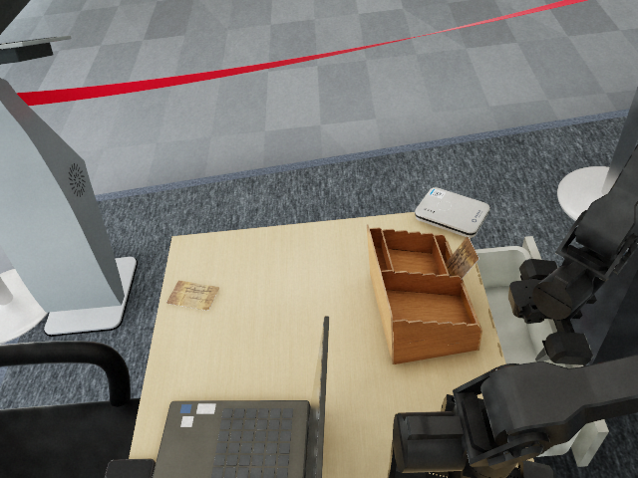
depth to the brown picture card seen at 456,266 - 94.3cm
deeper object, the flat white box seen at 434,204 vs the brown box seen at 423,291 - The flat white box
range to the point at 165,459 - 82.1cm
